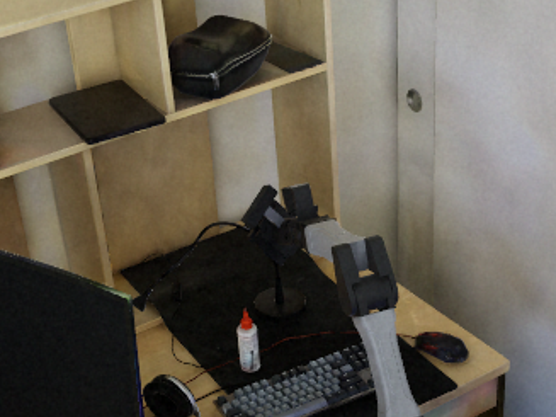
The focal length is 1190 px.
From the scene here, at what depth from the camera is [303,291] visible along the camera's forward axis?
2727 millimetres

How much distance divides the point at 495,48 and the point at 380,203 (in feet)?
2.370

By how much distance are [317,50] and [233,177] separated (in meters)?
0.469

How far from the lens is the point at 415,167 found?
10.562 feet

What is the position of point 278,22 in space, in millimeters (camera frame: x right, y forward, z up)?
(-1, 2765, 427)

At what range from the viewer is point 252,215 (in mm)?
2371

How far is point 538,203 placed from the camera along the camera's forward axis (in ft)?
9.025

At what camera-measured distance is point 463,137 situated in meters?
2.910

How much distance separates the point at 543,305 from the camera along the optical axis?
2.854 metres

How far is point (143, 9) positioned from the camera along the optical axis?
7.866ft

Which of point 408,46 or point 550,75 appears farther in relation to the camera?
point 408,46

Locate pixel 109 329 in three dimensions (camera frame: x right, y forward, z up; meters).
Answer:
(-0.262, 1.832, -0.188)

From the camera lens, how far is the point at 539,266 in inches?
110.94

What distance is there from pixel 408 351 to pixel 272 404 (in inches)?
13.50

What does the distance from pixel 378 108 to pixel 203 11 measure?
636mm

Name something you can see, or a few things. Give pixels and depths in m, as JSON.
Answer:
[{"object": "black computer monitor", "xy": [43, 359], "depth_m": 1.968}, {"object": "black case", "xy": [232, 51], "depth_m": 2.484}, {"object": "flat black slab", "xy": [99, 114], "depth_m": 2.455}, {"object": "black desktop microphone", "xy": [281, 308], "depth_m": 2.637}, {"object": "headphones", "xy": [179, 400], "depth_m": 2.292}]
